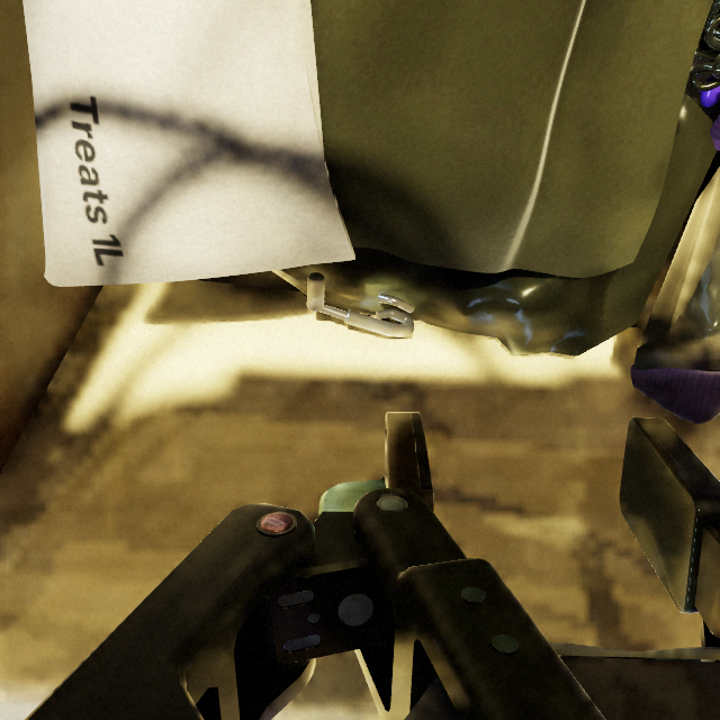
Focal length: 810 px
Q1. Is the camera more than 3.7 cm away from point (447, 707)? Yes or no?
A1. yes

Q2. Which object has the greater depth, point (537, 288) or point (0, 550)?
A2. point (537, 288)

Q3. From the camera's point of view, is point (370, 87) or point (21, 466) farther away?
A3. point (21, 466)

